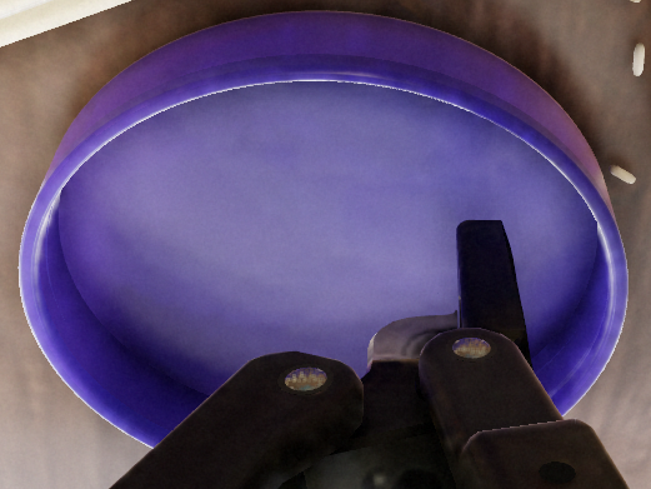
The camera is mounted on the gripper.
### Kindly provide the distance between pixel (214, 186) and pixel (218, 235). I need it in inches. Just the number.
0.4

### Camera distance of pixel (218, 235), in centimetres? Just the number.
18.4

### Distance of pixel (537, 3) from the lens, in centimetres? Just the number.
15.4

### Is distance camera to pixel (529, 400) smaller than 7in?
Yep.

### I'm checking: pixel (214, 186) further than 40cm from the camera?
Nope.

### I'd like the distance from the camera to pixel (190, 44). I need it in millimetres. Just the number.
155

